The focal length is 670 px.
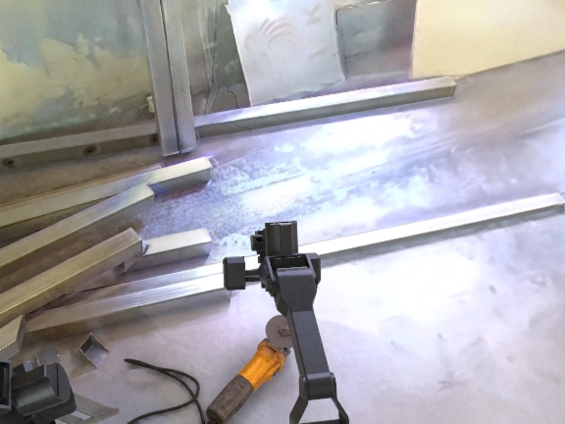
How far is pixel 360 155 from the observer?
207.0cm

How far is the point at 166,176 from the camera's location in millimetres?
1833

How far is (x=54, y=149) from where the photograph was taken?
185.5cm

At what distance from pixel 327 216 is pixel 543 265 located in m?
0.595

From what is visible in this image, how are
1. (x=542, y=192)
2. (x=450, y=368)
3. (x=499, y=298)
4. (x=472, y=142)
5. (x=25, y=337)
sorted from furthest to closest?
1. (x=472, y=142)
2. (x=542, y=192)
3. (x=499, y=298)
4. (x=450, y=368)
5. (x=25, y=337)

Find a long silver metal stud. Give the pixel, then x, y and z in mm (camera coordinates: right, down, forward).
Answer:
(348, 244), at (173, 86, 1768)

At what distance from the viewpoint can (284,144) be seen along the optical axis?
2065 millimetres

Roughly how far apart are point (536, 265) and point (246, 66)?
1003 millimetres

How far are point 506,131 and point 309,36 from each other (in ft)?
2.377

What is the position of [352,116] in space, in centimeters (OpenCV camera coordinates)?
(22.9, -31.4, 220.7)

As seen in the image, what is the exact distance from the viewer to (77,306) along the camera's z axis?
1.502 meters

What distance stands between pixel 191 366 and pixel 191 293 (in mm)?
173

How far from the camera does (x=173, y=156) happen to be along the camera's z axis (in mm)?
1967

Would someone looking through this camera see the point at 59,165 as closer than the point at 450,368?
No

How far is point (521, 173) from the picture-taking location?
2.100 m

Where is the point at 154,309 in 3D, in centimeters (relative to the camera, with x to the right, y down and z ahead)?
(-29.9, 22.8, 155.3)

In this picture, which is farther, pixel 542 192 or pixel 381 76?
pixel 381 76

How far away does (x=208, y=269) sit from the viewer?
1.653 meters
